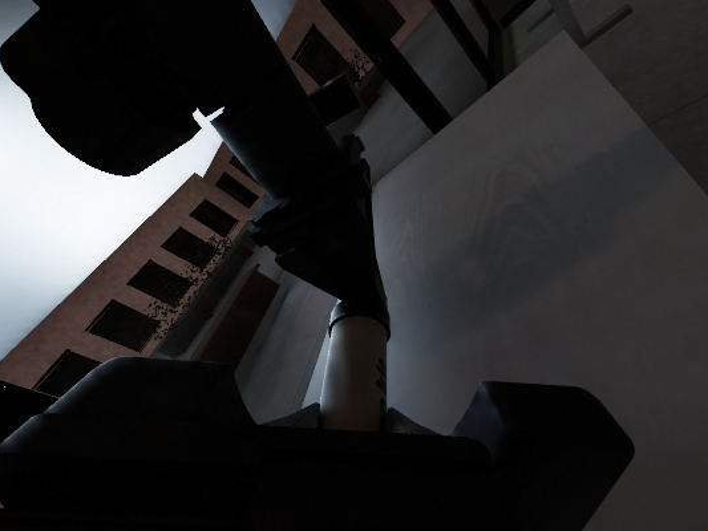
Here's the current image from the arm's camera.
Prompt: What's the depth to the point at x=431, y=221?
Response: 39.7 cm

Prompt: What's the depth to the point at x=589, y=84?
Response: 30.2 cm

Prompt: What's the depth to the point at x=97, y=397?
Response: 4.5 cm

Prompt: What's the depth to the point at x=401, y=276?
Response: 37.4 cm

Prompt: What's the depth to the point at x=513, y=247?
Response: 25.6 cm

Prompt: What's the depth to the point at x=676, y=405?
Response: 12.5 cm

